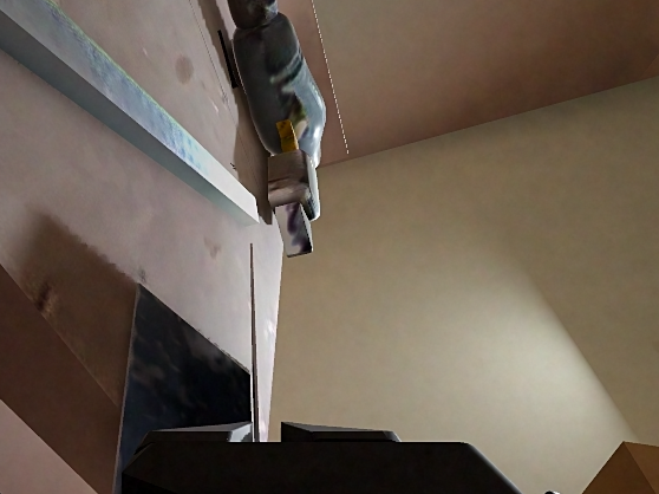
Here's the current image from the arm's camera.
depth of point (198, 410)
19.4 centimeters
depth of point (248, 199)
32.7 centimeters
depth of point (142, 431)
14.8 centimeters
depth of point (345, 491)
7.6 centimeters
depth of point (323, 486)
7.8 centimeters
